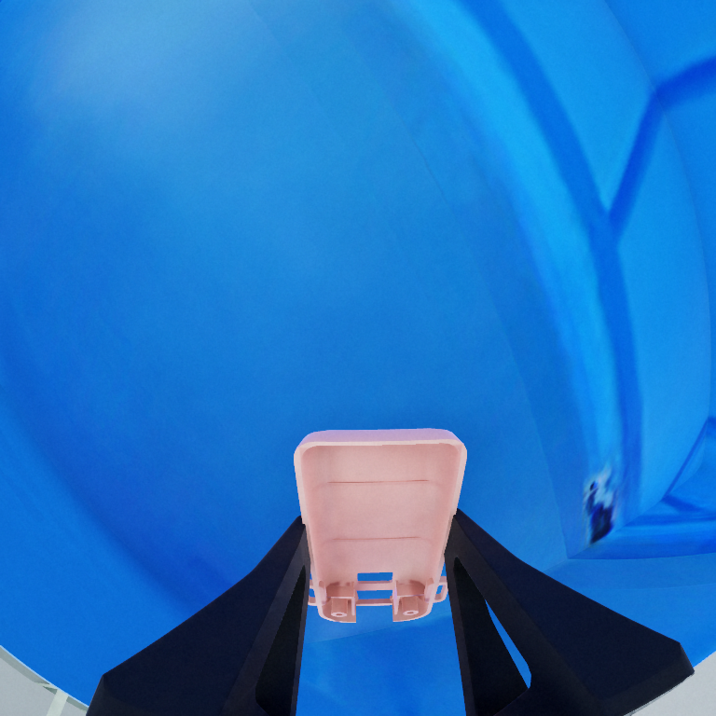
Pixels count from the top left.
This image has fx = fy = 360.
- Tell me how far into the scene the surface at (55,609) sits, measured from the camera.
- About 7.0 cm.
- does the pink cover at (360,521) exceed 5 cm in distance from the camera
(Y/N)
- Y.
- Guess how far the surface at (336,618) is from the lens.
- About 11.1 cm.
